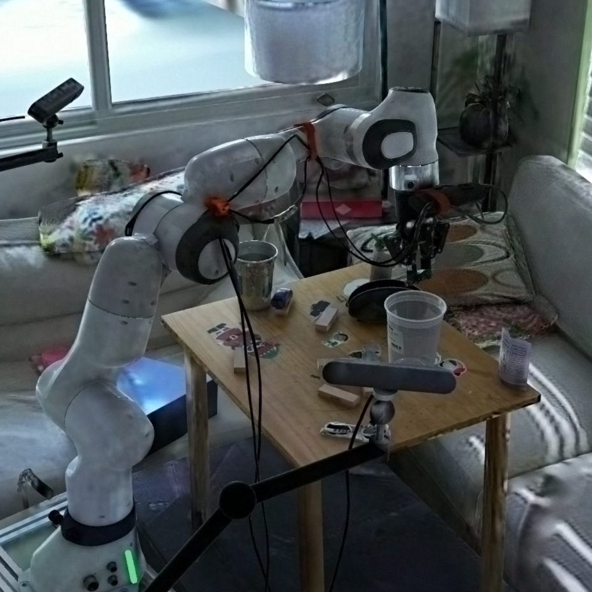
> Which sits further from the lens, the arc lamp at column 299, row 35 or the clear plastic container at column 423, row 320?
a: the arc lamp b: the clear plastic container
a
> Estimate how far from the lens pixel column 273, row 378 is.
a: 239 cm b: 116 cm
a
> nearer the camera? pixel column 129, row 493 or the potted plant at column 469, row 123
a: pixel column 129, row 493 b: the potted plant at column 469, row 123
a
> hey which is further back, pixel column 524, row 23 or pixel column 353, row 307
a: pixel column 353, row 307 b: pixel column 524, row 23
b
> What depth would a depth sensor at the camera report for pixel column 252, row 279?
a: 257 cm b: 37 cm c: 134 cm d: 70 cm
a
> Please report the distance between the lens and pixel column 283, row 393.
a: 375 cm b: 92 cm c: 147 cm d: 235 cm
d
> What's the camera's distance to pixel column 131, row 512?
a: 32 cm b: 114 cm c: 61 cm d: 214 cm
d
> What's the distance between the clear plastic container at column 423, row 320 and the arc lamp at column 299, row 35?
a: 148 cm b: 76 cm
a
